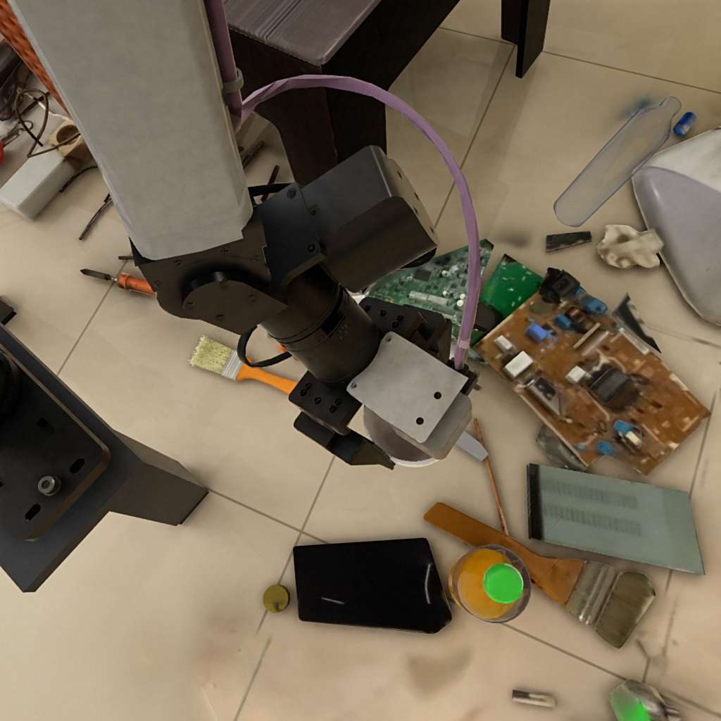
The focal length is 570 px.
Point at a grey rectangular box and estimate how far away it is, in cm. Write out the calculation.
Location: (584, 524)
Opposite edges: (527, 503), (696, 534)
Size in pixels = sqrt((696 - 527)^2 + (534 - 503)^2) = 172 px
Actual size: about 18.3 cm
Distance from the camera = focal length * actual size / size in pixels = 570 * 18.3 / 172 = 60.6 cm
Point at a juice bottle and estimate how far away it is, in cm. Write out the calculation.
Location: (485, 594)
Opposite edges: (473, 615), (509, 549)
Size in pixels = sqrt((509 - 473)^2 + (615 - 549)^2) = 75 px
Actual size: about 6.5 cm
Distance from the camera = focal length * actual size / size in pixels = 570 * 6.5 / 75 = 49.4 cm
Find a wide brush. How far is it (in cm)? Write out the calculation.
Location: (562, 586)
Opposite edges: (423, 515), (603, 598)
Size in pixels = sqrt((603 - 423)^2 + (598 - 515)^2) = 198 px
Actual size: about 21.0 cm
Distance from the camera = focal length * actual size / size in pixels = 570 * 21.0 / 198 = 60.5 cm
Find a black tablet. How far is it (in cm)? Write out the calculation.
Location: (370, 579)
Opposite edges: (296, 594), (442, 584)
Size in pixels = sqrt((442 - 296)^2 + (594 - 584)^2) = 146 px
Actual size: about 16.5 cm
Distance from the camera = focal length * actual size / size in pixels = 570 * 16.5 / 146 = 64.4 cm
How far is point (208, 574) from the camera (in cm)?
67.4
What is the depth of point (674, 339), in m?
0.717
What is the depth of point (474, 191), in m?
0.815
